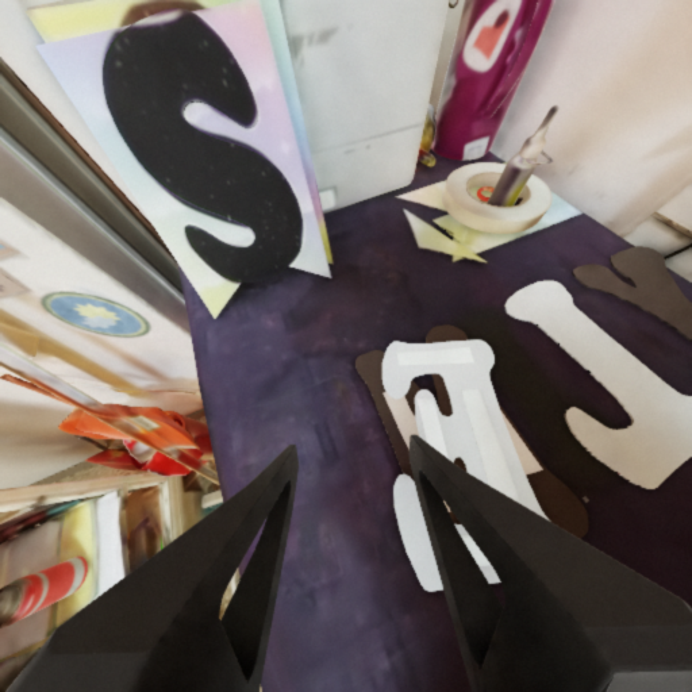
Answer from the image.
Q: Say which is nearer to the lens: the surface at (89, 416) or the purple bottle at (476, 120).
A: the purple bottle at (476, 120)
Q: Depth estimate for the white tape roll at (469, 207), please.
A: 11.4 in
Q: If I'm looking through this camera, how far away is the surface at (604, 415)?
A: 7.7 in
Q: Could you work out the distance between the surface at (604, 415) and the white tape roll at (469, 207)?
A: 10.7 in
